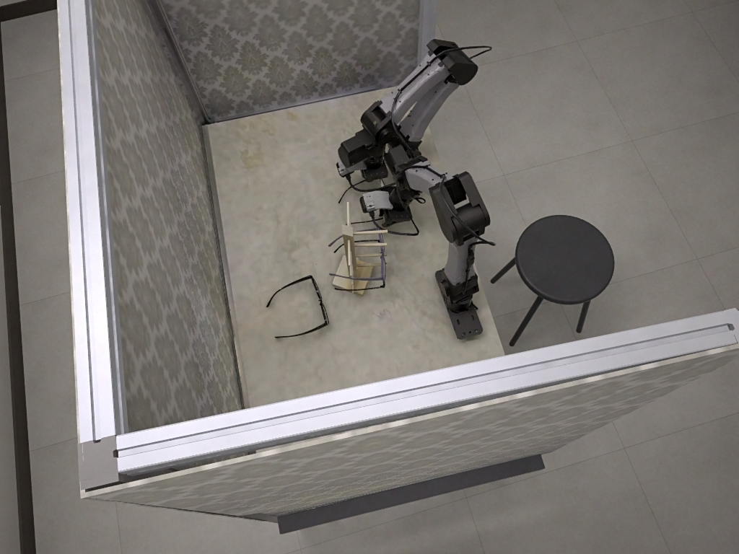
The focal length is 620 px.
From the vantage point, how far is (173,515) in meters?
2.18

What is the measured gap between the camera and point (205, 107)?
1938 millimetres

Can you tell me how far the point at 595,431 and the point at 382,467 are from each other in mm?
1473

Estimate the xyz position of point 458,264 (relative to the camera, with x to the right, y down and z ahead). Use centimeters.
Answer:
(20.6, -2.9, 142.3)

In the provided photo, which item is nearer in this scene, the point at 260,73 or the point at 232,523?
the point at 260,73

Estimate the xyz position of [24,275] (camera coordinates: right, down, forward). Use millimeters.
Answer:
(-1430, -7, 2560)

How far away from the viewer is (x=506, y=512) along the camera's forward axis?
7.043ft

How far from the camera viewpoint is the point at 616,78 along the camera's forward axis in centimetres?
286.0

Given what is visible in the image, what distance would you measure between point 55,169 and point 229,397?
1843 millimetres

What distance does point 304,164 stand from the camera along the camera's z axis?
1.85 m

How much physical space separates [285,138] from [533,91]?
4.786 ft

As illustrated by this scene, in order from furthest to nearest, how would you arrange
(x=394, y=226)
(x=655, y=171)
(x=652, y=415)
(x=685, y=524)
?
(x=655, y=171) → (x=652, y=415) → (x=685, y=524) → (x=394, y=226)

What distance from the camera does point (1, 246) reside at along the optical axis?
2.52 metres

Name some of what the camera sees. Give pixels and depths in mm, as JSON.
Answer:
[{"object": "wooden display rack", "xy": [346, 265], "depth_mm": 1701}, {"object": "black sunglasses", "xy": [307, 278], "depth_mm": 1660}]

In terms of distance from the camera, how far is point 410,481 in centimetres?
147.5

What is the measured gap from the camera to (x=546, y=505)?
215.2 cm

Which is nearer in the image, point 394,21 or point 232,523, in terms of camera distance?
point 394,21

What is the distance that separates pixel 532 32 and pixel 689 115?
81.8 cm
